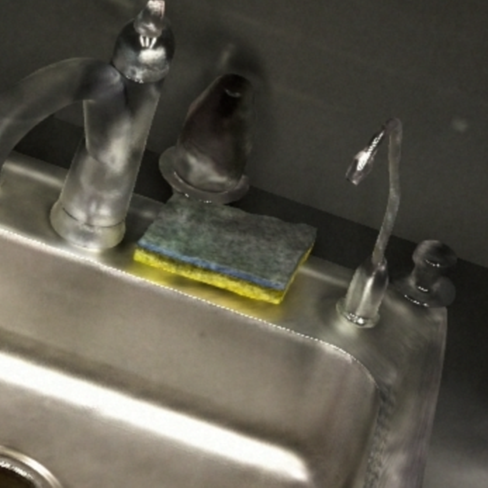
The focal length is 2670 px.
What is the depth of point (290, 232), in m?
2.01
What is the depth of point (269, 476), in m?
2.01
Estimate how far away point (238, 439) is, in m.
2.02
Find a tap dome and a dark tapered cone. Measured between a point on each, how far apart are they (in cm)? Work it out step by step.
Tap dome: at (144, 47), depth: about 187.0 cm
Dark tapered cone: at (200, 141), depth: about 199.8 cm
Gap in the image plane: about 7.5 cm
Depth gap = 199.8 - 187.0 = 12.8 cm
Total distance = sqrt(gap in the image plane^2 + depth gap^2) = sqrt(7.5^2 + 12.8^2) = 14.8 cm
